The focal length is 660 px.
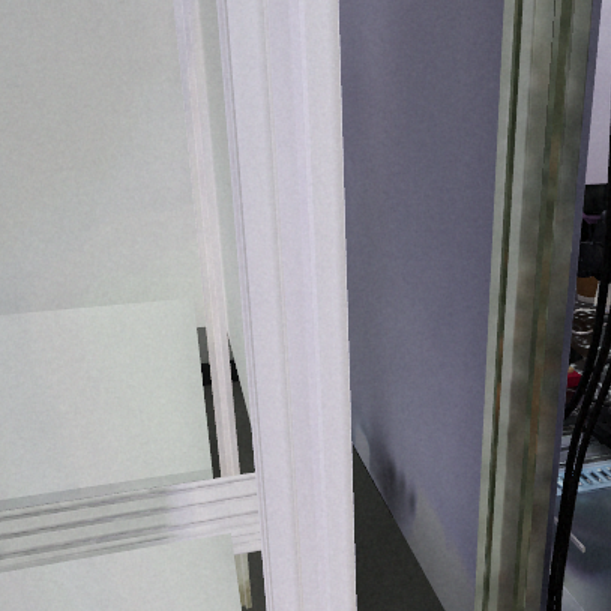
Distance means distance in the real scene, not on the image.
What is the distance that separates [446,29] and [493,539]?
1.107ft

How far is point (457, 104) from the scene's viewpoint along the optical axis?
0.446 m

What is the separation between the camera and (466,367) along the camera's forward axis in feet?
1.529

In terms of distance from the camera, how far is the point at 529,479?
1.180 feet

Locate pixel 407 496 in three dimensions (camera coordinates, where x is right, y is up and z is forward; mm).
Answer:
(104, -189, 634)

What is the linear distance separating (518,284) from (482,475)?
0.408 ft

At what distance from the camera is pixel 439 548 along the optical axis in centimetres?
55.5

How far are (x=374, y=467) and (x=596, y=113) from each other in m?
1.073

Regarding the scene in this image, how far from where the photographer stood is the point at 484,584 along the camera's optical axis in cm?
38.8

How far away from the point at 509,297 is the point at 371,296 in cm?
37.9

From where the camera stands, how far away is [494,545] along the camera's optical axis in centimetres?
36.6

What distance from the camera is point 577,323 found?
1.069 m

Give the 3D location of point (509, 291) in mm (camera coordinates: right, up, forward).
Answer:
(105, 7, 325)

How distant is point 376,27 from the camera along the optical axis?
2.000 feet

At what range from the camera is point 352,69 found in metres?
0.703

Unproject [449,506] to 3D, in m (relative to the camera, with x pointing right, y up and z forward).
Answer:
(0.121, -0.165, 0.522)
